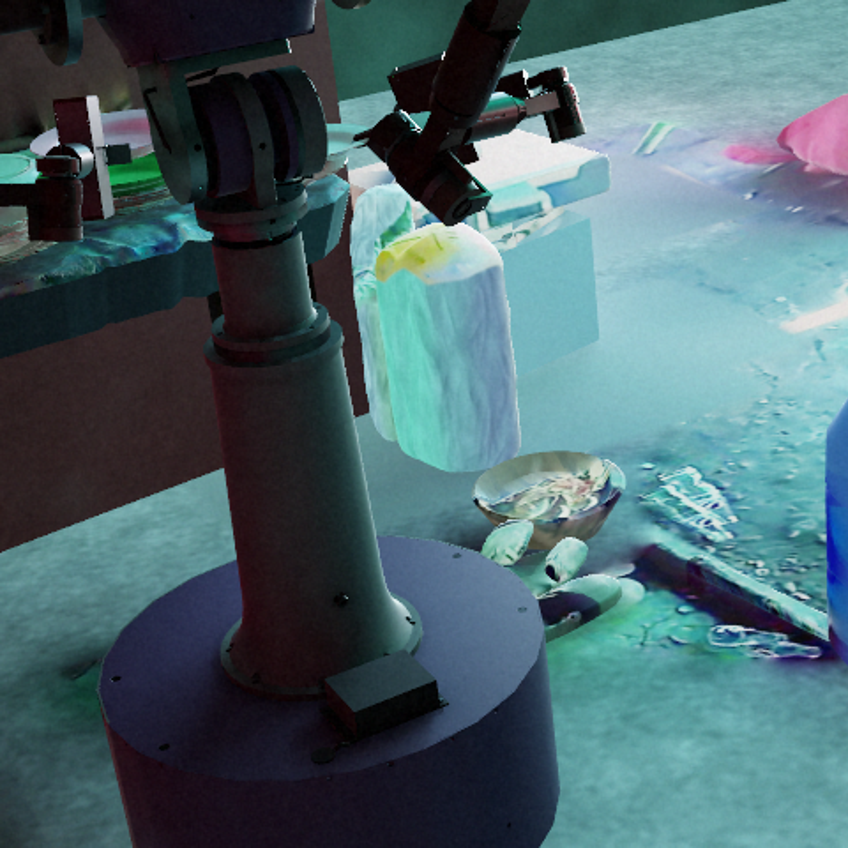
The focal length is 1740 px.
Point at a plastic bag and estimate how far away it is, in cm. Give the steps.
Position in the image: (417, 287)
Endpoints: (433, 223), (461, 471)
Apparent size = √((461 - 433)² + (471 - 223)²) = 250 px
Real size ≈ 46.2 cm
Distance = focal length · real size / apparent size = 1740 · 46.2 / 250 = 321.6 cm
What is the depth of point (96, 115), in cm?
232.9
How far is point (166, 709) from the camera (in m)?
2.08
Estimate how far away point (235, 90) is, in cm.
185.2
